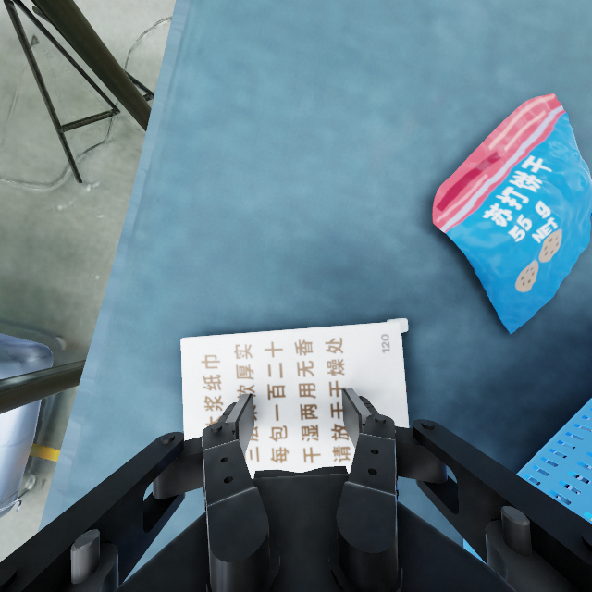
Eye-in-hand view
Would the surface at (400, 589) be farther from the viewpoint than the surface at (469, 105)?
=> no
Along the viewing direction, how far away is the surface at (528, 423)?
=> about 6.1 inches
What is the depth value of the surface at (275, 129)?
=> about 6.4 inches
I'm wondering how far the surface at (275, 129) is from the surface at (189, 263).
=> about 4.6 inches
